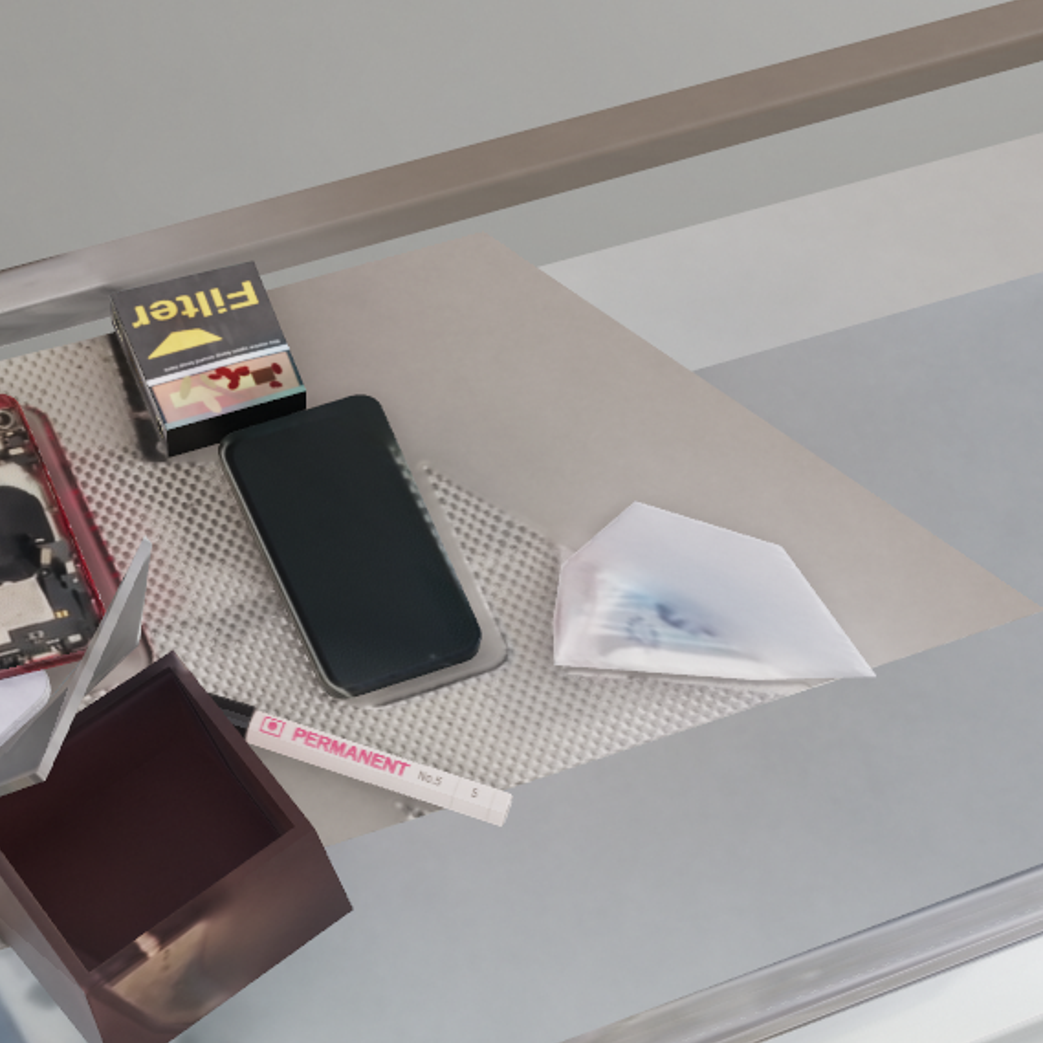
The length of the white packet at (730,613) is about 0.4 feet.
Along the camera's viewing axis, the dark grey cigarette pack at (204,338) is 4.3 feet out.
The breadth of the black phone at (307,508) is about 0.3 feet.
